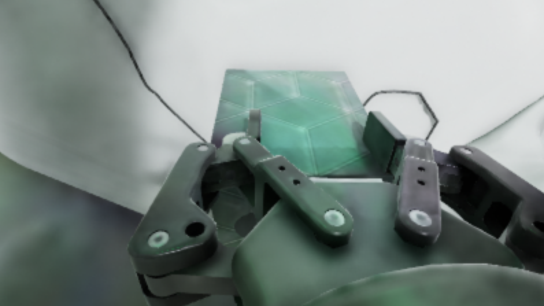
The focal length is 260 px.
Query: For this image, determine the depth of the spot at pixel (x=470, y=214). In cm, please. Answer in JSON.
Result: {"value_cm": 11.6}
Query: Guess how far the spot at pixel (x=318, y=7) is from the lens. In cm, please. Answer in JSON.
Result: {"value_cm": 21.4}
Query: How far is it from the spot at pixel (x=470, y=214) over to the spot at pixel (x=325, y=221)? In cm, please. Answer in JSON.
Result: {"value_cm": 8.4}
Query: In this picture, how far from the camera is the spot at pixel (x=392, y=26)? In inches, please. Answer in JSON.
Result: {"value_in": 8.9}
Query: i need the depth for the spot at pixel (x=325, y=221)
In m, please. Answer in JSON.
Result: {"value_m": 0.074}
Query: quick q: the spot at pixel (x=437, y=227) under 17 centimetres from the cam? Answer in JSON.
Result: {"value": true}
